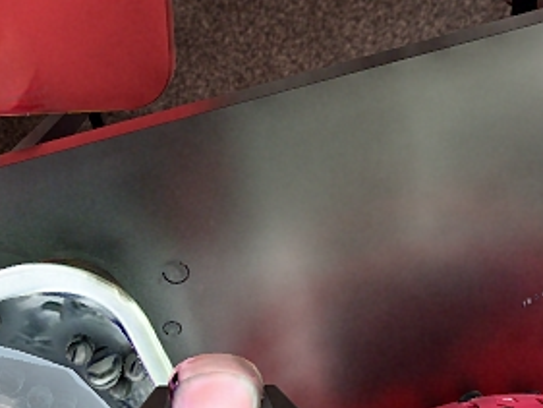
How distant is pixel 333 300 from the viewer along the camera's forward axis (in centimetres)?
23.9

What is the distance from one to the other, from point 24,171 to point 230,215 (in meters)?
0.090

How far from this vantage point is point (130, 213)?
20.3cm

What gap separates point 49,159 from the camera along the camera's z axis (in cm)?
18.8

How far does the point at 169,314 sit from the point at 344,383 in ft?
0.360

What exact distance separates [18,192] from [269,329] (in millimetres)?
138

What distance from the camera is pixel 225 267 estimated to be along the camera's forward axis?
221mm

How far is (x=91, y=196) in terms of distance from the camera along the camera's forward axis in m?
0.197

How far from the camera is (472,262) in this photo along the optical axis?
24.2 centimetres

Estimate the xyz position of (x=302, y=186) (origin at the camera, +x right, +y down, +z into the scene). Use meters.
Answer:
(0.010, -0.005, 0.212)

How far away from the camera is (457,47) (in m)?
0.201

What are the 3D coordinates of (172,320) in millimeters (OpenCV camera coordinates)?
(-52, 60, 228)

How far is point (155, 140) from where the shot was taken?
0.193m

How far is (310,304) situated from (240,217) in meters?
0.061

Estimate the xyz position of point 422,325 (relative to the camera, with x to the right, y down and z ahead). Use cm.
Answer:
(7.5, 6.6, 25.4)

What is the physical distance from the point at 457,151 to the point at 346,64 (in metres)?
0.059

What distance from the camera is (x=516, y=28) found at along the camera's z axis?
203mm
